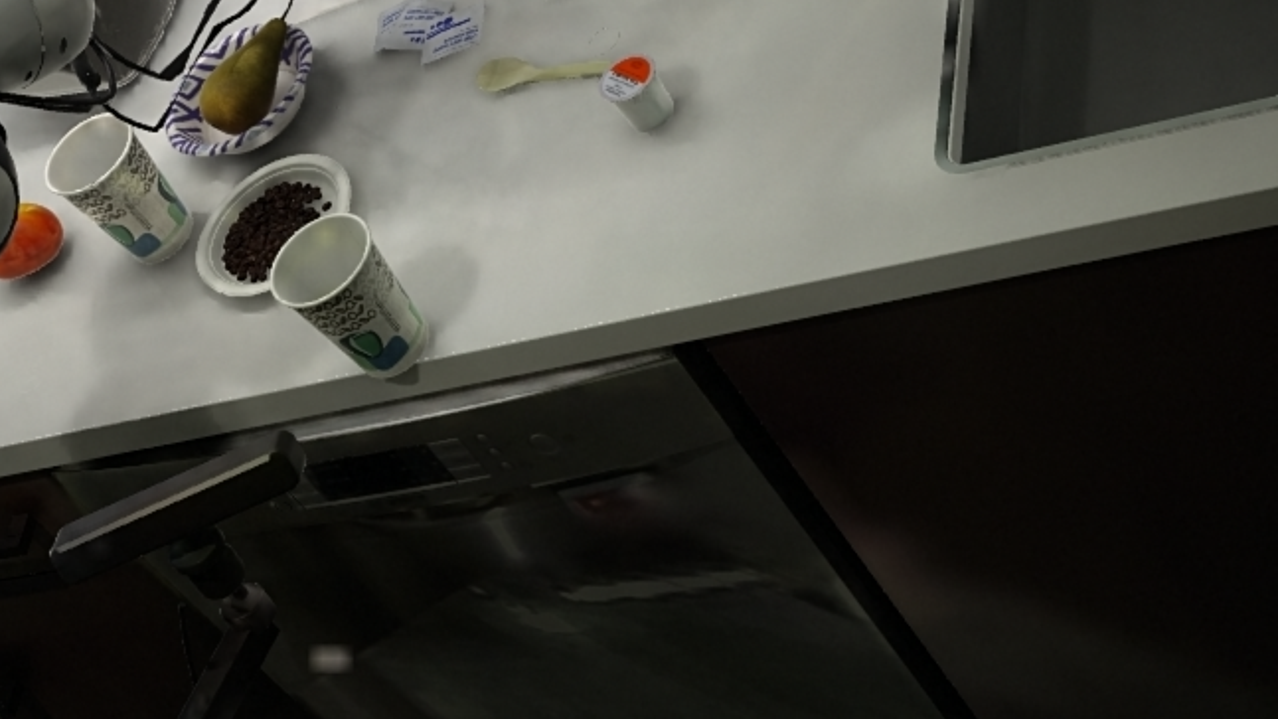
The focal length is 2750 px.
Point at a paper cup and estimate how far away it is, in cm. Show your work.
Position in the image: (319, 267)
Opposite edges: (294, 234), (418, 358)
Size in pixels = √((418 - 294)² + (358 - 234)²) = 175 px
Real size ≈ 13.5 cm
Distance = focal length × real size / size in pixels = 2750 × 13.5 / 175 = 212.1 cm
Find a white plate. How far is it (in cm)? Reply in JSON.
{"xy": [224, 216], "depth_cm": 234.7}
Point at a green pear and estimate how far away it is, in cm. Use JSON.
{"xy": [251, 68], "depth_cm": 238.2}
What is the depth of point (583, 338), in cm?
207.8
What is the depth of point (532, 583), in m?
2.382
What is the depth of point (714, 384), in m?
2.137
